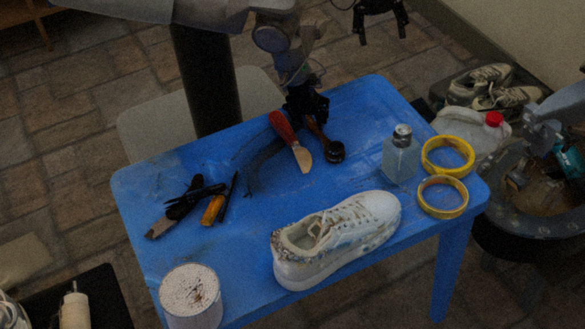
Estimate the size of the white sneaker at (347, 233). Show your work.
Physical size ≈ 25.3 cm
Opposite edges: (273, 267), (401, 210)
Size in pixels = √((401 − 273)² + (267 − 210)²) = 140 px
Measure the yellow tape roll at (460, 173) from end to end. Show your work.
Physical size ≈ 10.2 cm
Opposite edges: (421, 151), (474, 160)
Size in pixels = √((474 − 421)² + (160 − 151)²) = 54 px
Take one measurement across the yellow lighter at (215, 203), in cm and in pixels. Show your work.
Physical size ≈ 7.6 cm
Opposite edges: (204, 225), (222, 191)
Size in pixels = √((222 − 204)² + (225 − 191)²) = 38 px
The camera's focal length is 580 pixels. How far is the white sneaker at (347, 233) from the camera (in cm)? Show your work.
Depth = focal length × physical size / size in pixels = 580 × 25.3 / 140 = 104.8 cm
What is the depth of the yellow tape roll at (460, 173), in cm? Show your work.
Depth = focal length × physical size / size in pixels = 580 × 10.2 / 54 = 109.6 cm
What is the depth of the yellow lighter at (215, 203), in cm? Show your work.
Depth = focal length × physical size / size in pixels = 580 × 7.6 / 38 = 116.0 cm
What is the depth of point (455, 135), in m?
1.571
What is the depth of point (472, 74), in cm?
189.0
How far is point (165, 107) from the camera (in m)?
1.707
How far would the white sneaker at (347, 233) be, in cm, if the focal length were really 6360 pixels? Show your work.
Depth = focal length × physical size / size in pixels = 6360 × 25.3 / 140 = 1149.3 cm
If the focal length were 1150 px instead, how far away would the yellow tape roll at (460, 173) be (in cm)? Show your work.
Depth = focal length × physical size / size in pixels = 1150 × 10.2 / 54 = 217.2 cm
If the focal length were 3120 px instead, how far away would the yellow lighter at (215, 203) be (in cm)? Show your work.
Depth = focal length × physical size / size in pixels = 3120 × 7.6 / 38 = 624.0 cm
